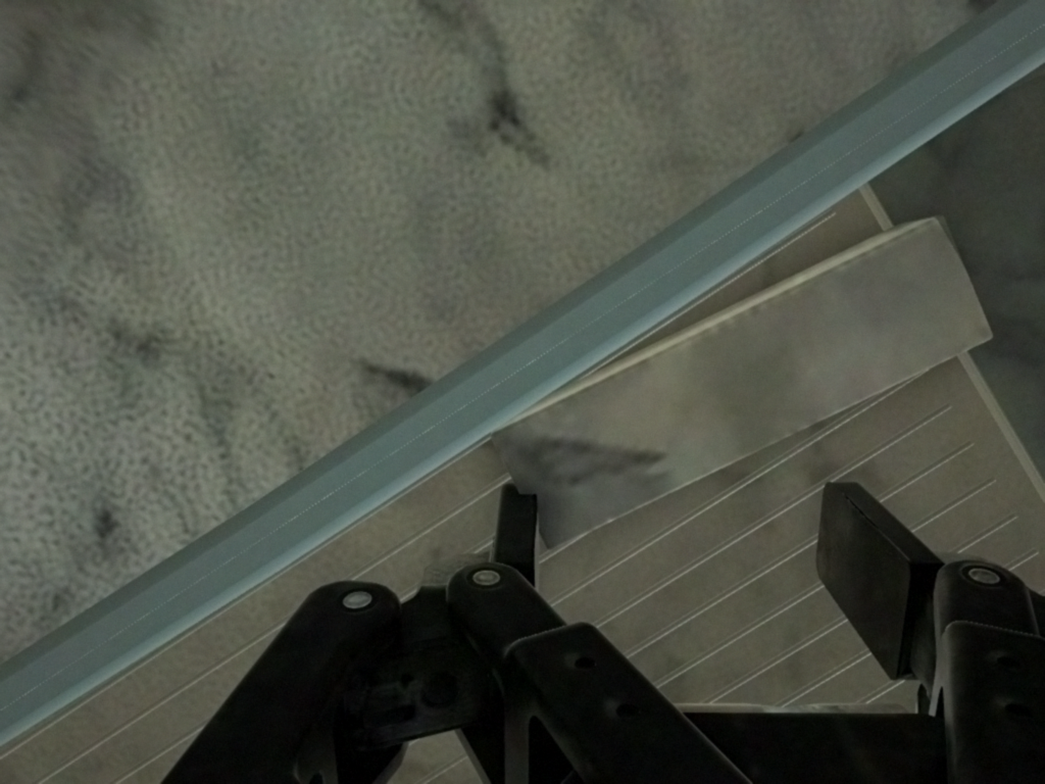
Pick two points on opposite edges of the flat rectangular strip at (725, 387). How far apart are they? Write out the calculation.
Real size ≈ 9.6 cm
Opposite edges: (517, 489), (966, 270)
Apparent size = sqrt((966 - 517)^2 + (489 - 270)^2) = 500 px
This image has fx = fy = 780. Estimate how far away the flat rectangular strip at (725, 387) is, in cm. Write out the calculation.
Depth = focal length * real size / apparent size = 780 * 9.6 / 500 = 15.0 cm
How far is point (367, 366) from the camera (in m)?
0.171
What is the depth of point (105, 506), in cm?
17.5
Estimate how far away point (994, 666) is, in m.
0.088
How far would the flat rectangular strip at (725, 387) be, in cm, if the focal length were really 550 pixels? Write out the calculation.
Depth = focal length * real size / apparent size = 550 * 9.6 / 500 = 10.6 cm
